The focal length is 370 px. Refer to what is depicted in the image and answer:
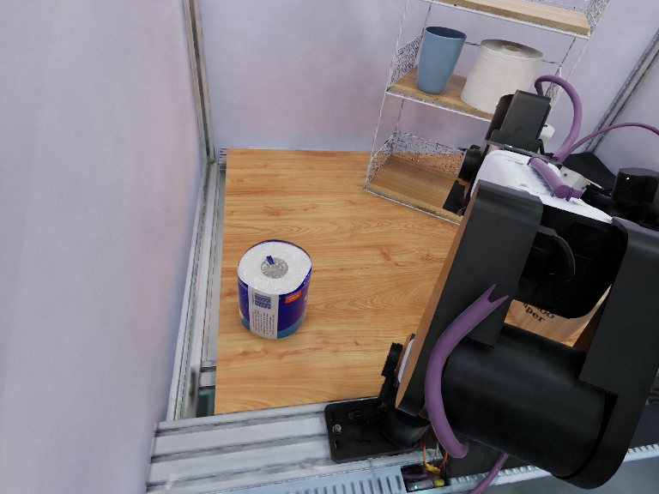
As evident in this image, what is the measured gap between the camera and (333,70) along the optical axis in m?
0.940

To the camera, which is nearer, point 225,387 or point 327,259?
point 225,387

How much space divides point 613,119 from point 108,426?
57.70 inches

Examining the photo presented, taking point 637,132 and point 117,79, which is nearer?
point 117,79

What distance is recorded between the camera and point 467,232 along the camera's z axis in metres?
0.170

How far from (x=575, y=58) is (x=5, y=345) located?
1.314 m

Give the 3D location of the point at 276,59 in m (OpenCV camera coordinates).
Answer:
(-0.127, -0.452, 0.900)

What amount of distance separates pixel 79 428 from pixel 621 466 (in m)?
0.642

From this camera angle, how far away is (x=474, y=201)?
17.3 cm

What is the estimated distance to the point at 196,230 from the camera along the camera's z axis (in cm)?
81.2

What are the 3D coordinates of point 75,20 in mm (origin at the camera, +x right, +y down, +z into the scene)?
(-197, -175, 289)

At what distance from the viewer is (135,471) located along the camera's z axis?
0.398 m

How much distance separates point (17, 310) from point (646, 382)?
0.310 m

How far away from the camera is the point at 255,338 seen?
0.584 metres

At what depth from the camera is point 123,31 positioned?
0.403 meters

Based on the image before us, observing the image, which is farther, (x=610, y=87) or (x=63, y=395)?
(x=610, y=87)

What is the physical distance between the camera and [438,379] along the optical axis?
169 mm
